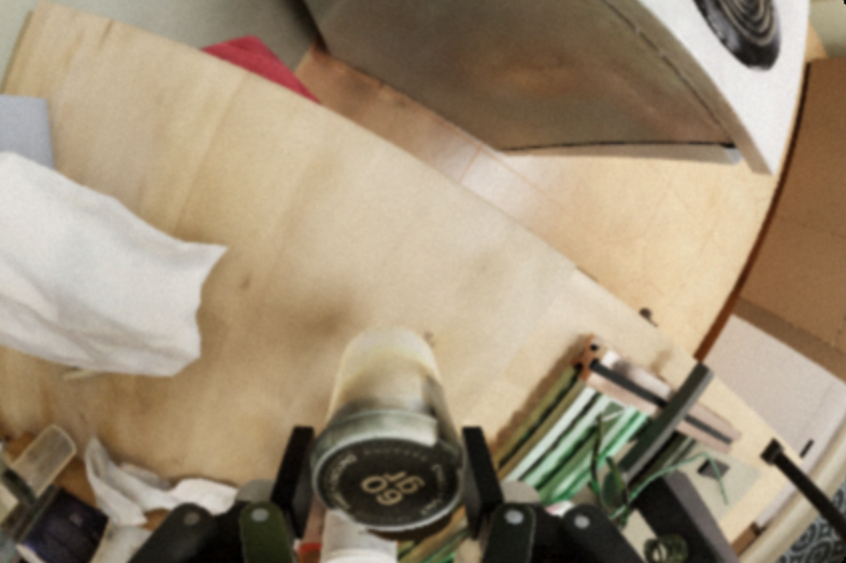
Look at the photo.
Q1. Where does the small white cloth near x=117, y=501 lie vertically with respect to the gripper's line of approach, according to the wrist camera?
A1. 7 inches down in the wrist view.

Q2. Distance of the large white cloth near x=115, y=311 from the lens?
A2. Maybe 6 inches.

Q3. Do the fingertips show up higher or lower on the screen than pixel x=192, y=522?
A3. The fingertips are higher in the picture.

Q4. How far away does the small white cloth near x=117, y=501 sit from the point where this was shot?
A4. It's 10 inches away.

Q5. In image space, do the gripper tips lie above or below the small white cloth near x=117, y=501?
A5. In the image, the gripper tips are above the small white cloth near x=117, y=501.

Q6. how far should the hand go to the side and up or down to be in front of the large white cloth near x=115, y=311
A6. 6 inches left and 1 inch up, roughly.

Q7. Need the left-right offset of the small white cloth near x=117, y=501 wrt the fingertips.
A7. For the small white cloth near x=117, y=501: 11 inches left.

